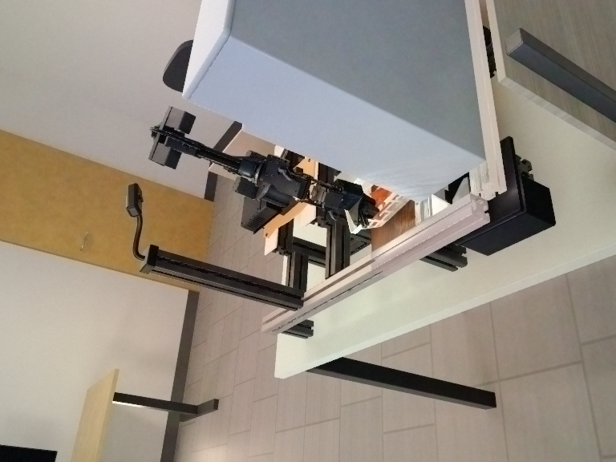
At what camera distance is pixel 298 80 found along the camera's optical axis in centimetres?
71.9

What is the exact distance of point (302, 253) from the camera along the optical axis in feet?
4.429

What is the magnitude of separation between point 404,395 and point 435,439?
0.776 ft

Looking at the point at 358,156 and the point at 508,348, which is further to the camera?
the point at 508,348

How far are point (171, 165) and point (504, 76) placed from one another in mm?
649

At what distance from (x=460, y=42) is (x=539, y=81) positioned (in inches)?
18.05

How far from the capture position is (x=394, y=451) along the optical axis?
7.061 ft

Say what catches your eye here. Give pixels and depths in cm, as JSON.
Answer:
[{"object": "white basket", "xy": [391, 212], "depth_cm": 109.2}]

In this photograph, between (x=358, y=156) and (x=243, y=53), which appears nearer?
(x=243, y=53)

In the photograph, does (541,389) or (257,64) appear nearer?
(257,64)

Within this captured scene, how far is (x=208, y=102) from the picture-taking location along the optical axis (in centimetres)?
76.2

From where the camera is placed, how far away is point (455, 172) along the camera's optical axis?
0.882 metres

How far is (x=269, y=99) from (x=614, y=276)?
1.288 m

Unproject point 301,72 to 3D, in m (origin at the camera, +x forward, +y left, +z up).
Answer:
(0.707, 0.008, 0.201)

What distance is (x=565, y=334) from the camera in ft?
5.481

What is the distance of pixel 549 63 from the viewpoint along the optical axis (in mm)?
526

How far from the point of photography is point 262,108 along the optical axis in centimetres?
76.9

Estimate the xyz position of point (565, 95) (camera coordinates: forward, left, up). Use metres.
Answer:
(0.554, -0.256, 0.135)
